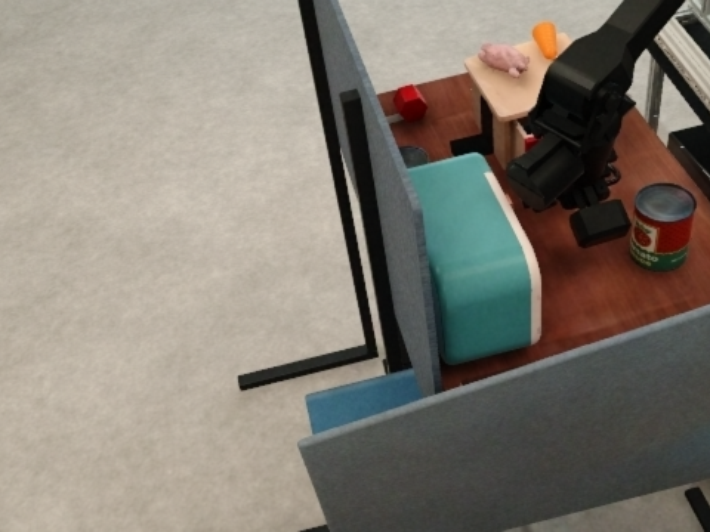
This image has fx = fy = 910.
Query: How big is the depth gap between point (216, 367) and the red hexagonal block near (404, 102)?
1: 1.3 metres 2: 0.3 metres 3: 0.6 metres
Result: 3
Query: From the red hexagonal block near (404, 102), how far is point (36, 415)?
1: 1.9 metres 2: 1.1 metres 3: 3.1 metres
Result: 2
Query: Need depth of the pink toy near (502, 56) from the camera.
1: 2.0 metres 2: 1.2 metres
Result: 2
